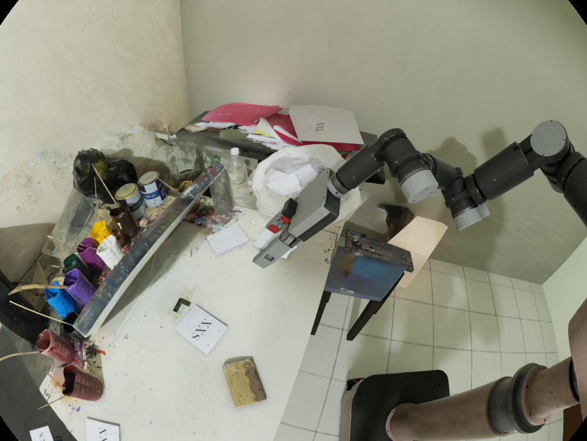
The spot at (x=133, y=221) is it farther from camera than the spot at (x=54, y=298)?
A. Yes
B. No
=> A.
The spot at (x=391, y=421) is it farther from camera than the wooden block located at (x=240, y=374)?
A. No
B. Yes
=> B.
The purple cup located at (x=83, y=291) is it farther from camera than the dark brown cup located at (x=125, y=228)?
A. Yes
B. No
=> B.
The white printed card located at (x=208, y=327) is it farther from camera than the spot at (x=412, y=155)?
A. Yes
B. No
=> A.
The spot at (x=362, y=323) is it farther from camera than the spot at (x=206, y=324)?
A. Yes
B. No
=> A.
Kindly provide the distance between the dark brown cup located at (x=125, y=228) and the white printed card located at (x=208, y=327).
A. 46.2 cm
B. 89.7 cm
C. 338.1 cm
D. 174.1 cm
=> A.
Tell me the distance from the viewpoint to the spot at (x=357, y=433).
A. 290.6 cm
B. 111.0 cm
C. 68.6 cm
D. 179.6 cm
=> C.
How far apart are the purple cup located at (x=83, y=291) and the wooden block located at (x=240, y=374) in real space, point to point?
A. 50.4 cm
B. 15.3 cm
C. 33.9 cm
D. 22.8 cm
=> A.
